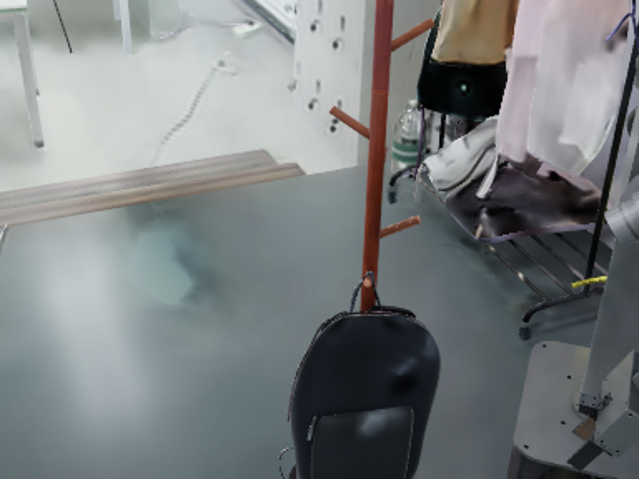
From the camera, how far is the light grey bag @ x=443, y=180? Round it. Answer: 3.3 metres
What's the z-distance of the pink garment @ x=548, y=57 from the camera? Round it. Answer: 2.8 metres
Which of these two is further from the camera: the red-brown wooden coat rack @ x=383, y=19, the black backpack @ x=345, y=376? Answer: The black backpack
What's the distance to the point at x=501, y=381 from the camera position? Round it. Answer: 2.8 metres
